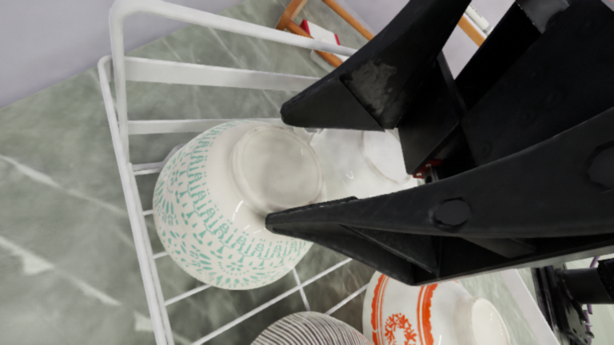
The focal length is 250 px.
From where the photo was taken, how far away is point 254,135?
0.134m

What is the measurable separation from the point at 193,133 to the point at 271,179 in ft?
0.459

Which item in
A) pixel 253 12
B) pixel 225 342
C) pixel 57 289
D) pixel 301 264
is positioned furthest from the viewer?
pixel 253 12

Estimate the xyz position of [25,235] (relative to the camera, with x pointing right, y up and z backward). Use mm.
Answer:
(-171, -38, -149)

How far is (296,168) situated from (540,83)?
0.353ft

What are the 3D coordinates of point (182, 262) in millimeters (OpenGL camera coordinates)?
(-70, -51, -139)

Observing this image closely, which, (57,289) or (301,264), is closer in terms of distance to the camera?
(57,289)

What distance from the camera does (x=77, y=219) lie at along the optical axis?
0.165 m

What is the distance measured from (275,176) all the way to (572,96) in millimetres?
114

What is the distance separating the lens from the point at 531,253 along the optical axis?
6.3 cm

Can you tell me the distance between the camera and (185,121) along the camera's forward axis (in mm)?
170

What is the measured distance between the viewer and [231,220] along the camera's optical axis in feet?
0.398

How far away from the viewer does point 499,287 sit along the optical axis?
401mm

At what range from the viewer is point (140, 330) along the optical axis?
0.520 ft

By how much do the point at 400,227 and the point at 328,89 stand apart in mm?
89

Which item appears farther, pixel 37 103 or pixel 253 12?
pixel 253 12

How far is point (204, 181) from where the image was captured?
0.406 feet
